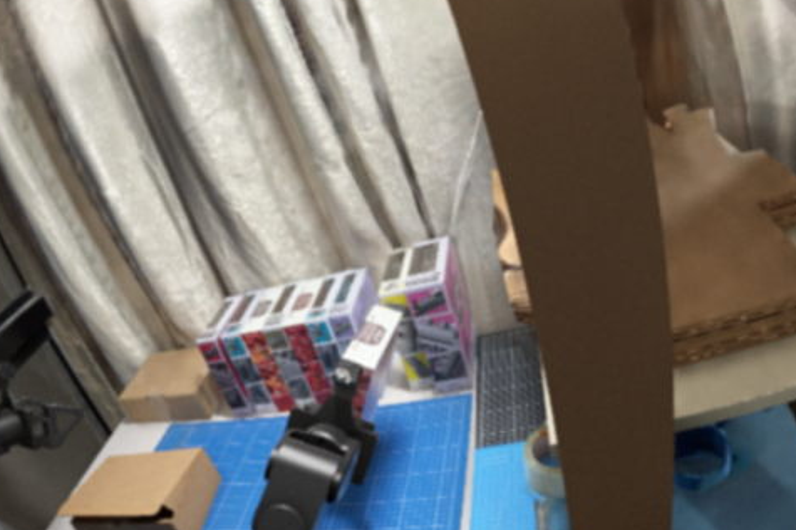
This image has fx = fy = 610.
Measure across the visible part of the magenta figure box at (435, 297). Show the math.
Real span ≈ 25.3 cm
Edges: (420, 243), (462, 390)
Apparent span = √((462 - 420)² + (390 - 243)²) = 153 px
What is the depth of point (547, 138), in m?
0.30
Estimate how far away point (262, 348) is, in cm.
101.2
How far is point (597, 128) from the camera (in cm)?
28.7
